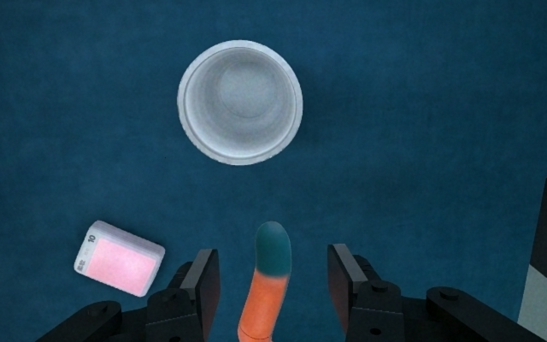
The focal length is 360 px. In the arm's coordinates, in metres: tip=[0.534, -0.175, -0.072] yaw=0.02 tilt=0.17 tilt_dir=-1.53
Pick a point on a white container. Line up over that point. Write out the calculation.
White container: at (255, 86)
Spot straight below the gripper: (272, 242)
Offset right in the image ~ -0.009 m
Offset up in the image ~ 0.057 m
Image right, in the arm's axes = (cos(yaw), sin(yaw)) = (cos(0.02), sin(0.02)) = (1.000, 0.020)
Image up, in the arm's axes = (-sin(yaw), cos(yaw)) = (-0.020, 1.000)
Move = offset right * image right + offset up * image up = -0.009 * (1.000, 0.020) + 0.057 * (-0.020, 1.000) = (-0.010, 0.057) m
Goal = tip + move = (0.534, -0.175) + (-0.010, 0.057) = (0.524, -0.118) m
Distance to move = sqrt((-0.010)**2 + 0.057**2) = 0.058 m
Lined up already (within 0.02 m)? 0.058 >= 0.02, so no
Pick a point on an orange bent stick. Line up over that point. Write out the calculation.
Orange bent stick: at (261, 305)
Spot straight below the gripper: (272, 242)
Offset right in the image ~ -0.008 m
Offset up in the image ~ -0.034 m
Image right, in the arm's axes = (cos(yaw), sin(yaw)) = (cos(0.02), sin(0.02)) = (1.000, 0.020)
Image up, in the arm's axes = (-sin(yaw), cos(yaw)) = (-0.020, 1.000)
Move = offset right * image right + offset up * image up = -0.008 * (1.000, 0.020) + (-0.034) * (-0.020, 1.000) = (-0.007, -0.034) m
Goal = tip + move = (0.534, -0.175) + (-0.007, -0.034) = (0.527, -0.209) m
Distance to move = sqrt((-0.007)**2 + (-0.034)**2) = 0.035 m
Lined up already (within 0.02 m)? 0.035 >= 0.02, so no
